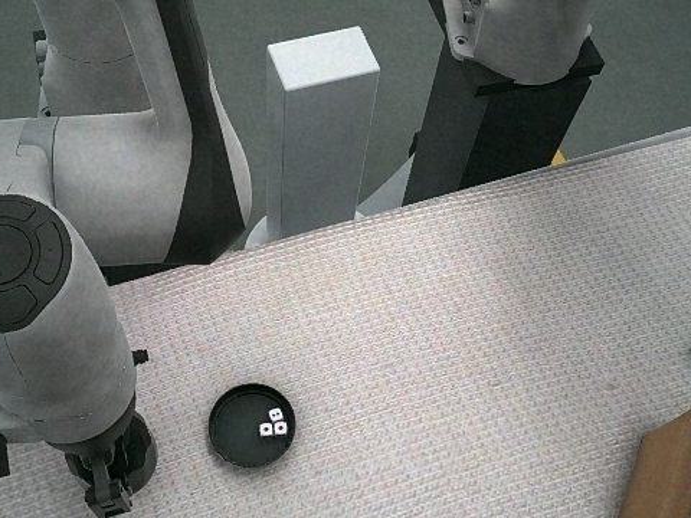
Distance (the surface at x=649, y=261, the round black tray at x=236, y=443) (cm): 48.9
farther from viewpoint the surface at x=134, y=196 vs the round black tray at x=236, y=443: round black tray at x=236, y=443
the brown cardboard box at x=665, y=453 camera range (cm): 73.7
